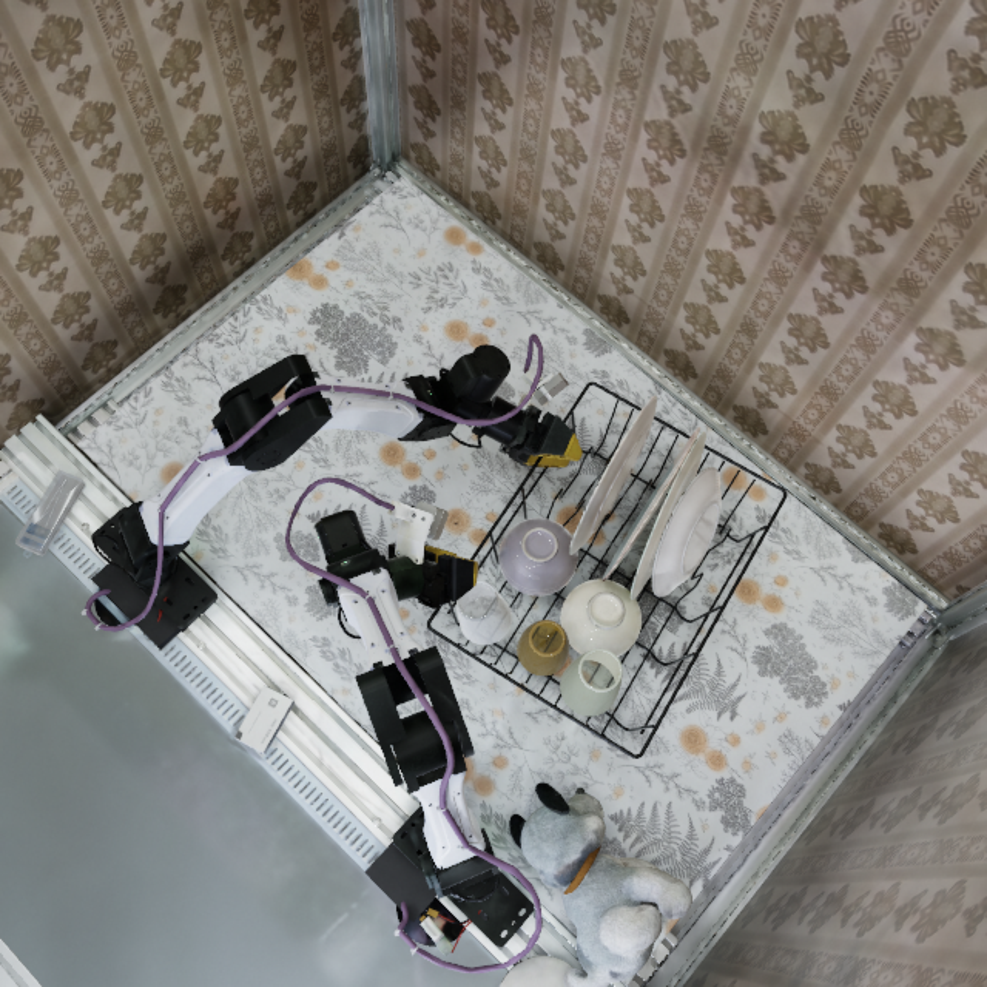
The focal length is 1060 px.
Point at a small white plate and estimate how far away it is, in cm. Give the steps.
Position in the image: (688, 551)
Edge pixels: (657, 596), (718, 473)
Span in the image = √((718 - 657)² + (596 - 473)²) = 137 px
Physical span ≈ 19.5 cm
Distance = focal length × physical span / span in the image = 1060 × 19.5 / 137 = 150.9 cm
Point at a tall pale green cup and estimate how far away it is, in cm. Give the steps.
Position in the image: (591, 688)
Edge pixels: (573, 661), (613, 702)
Span in the image = √((613 - 573)² + (702 - 661)²) = 57 px
Physical span ≈ 7.7 cm
Distance = focal length × physical span / span in the image = 1060 × 7.7 / 57 = 143.2 cm
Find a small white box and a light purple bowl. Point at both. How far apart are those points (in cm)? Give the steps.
Small white box: at (261, 727), depth ≈ 145.8 cm
Light purple bowl: at (537, 545), depth ≈ 150.1 cm
Difference across the image ≈ 45.4 cm
Depth difference = 150.1 - 145.8 = 4.3 cm
Straight-line distance = √(difference across the image² + depth difference²) = √(45.4² + 4.3²) = 45.6 cm
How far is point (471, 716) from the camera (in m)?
1.497
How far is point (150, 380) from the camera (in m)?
1.724
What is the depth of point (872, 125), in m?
1.091
